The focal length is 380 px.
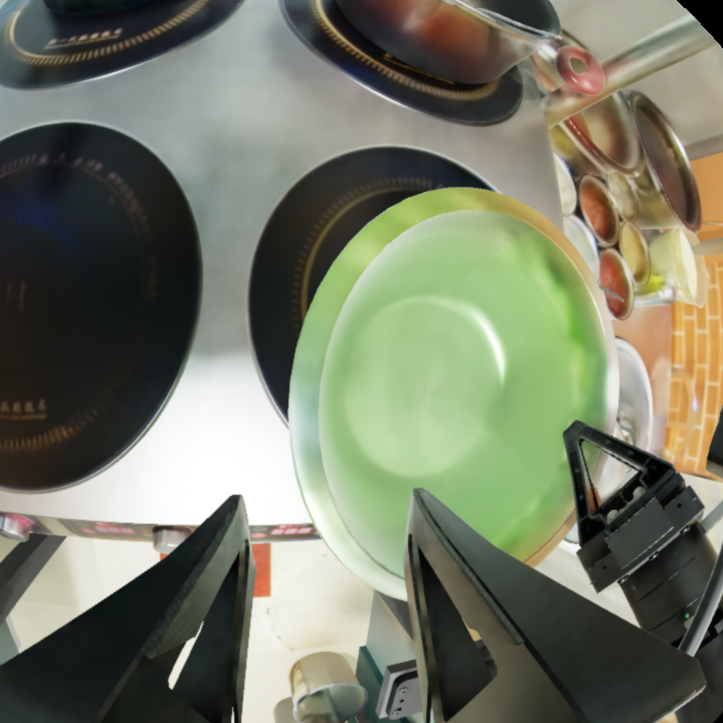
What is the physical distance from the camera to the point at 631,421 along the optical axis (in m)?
0.626

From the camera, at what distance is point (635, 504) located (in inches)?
5.94

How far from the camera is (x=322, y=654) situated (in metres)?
1.218

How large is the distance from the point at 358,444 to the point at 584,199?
2.019ft

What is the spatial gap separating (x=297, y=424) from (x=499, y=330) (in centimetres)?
18.0

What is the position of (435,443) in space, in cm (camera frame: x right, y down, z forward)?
(5.1, 5.5, 24.8)

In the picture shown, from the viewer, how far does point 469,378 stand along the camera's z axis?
0.842 feet

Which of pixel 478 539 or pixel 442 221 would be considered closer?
pixel 478 539

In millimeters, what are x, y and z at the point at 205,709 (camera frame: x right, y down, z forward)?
(-31, 76, 51)

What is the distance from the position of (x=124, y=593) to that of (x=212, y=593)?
0.059 ft

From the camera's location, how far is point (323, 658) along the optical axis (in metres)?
1.193

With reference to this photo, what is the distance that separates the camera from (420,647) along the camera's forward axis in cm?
7.0

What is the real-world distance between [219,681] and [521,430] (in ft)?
0.808

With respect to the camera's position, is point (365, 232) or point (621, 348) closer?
point (365, 232)

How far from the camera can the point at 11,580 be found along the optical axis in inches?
11.30

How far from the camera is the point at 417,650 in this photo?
0.071 m

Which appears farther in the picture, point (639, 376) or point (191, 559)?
point (639, 376)

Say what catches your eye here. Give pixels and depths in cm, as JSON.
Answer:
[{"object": "metal pot", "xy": [324, 673], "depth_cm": 110.2}]
